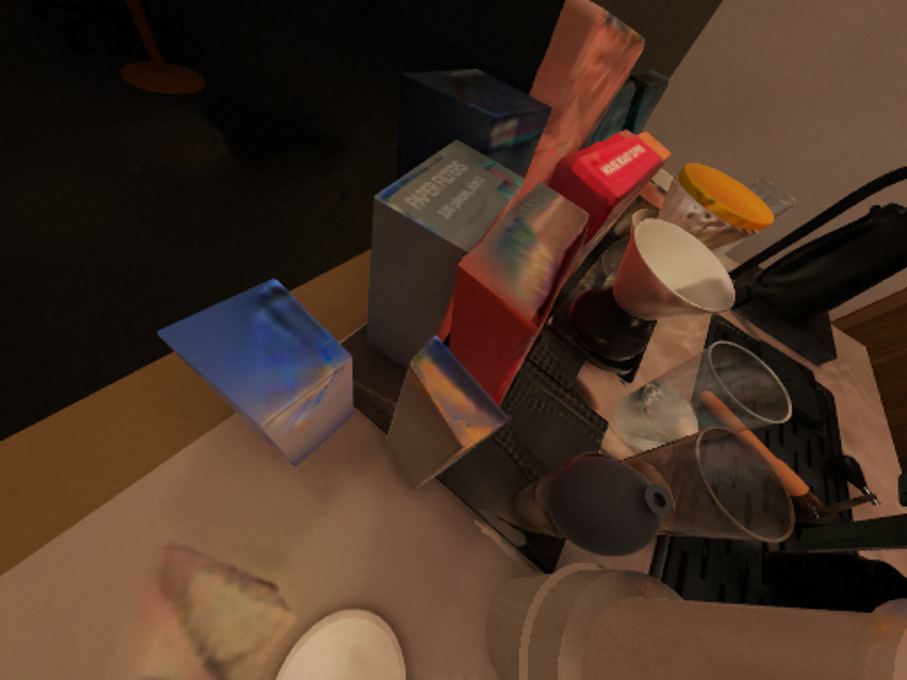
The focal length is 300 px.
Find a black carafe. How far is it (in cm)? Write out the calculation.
Location: (619, 328)
Edge pixels: (577, 298), (640, 352)
Apparent size = sqrt((640 - 577)**2 + (352 - 298)**2) = 83 px
Real size ~ 8.7 cm
Depth = focal length * real size / apparent size = 300 * 8.7 / 83 = 31.4 cm
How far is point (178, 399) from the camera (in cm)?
22.4
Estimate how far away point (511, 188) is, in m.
0.20
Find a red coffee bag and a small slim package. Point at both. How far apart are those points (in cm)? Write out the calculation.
Red coffee bag: at (514, 291), depth ~ 12.4 cm
Small slim package: at (443, 409), depth ~ 12.5 cm
Gap across the image ~ 5.7 cm
Depth gap = 12.5 - 12.4 = 0.1 cm
Distance = sqrt(gap across the image**2 + depth gap**2) = sqrt(5.7**2 + 0.1**2) = 5.7 cm
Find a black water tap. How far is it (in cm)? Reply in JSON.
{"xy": [789, 239], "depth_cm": 38.7}
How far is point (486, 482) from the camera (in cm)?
24.5
